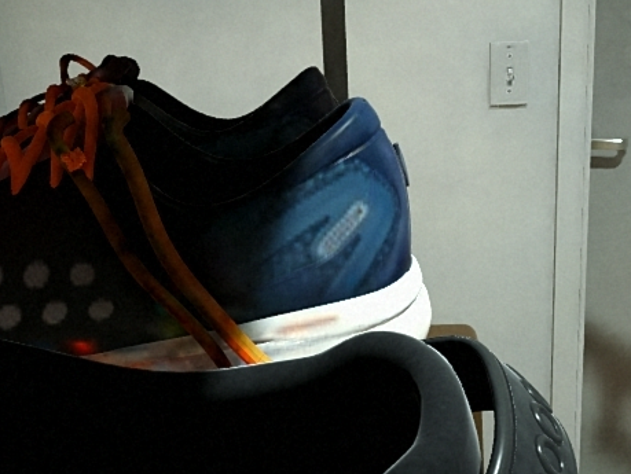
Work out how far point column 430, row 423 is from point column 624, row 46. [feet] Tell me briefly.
Straight line: 5.7 ft.
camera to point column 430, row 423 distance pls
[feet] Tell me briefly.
Maybe 0.4 ft.
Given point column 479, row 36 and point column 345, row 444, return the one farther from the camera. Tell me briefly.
It would be point column 479, row 36.
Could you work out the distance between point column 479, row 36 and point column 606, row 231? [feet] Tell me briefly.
About 2.2 ft, straight-line.
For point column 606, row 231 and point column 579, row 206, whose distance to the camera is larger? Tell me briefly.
Point column 606, row 231, by depth.
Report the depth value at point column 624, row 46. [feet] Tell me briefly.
Close to 5.5 ft.
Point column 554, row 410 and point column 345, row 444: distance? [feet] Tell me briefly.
About 4.9 ft, straight-line.
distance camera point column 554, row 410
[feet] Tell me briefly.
5.2 ft from the camera.
